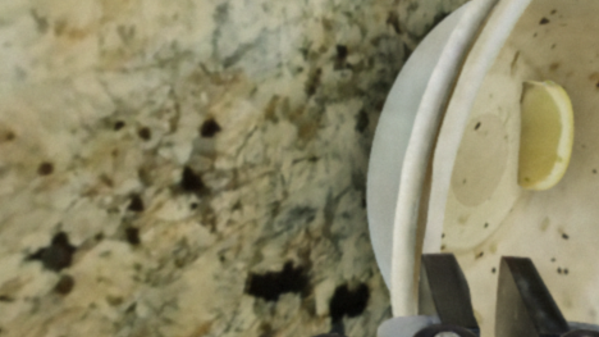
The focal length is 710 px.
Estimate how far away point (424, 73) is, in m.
0.247
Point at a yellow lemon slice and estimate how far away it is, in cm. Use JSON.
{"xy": [540, 164], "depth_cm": 33.5}
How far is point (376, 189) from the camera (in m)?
0.256
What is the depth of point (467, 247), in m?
0.321
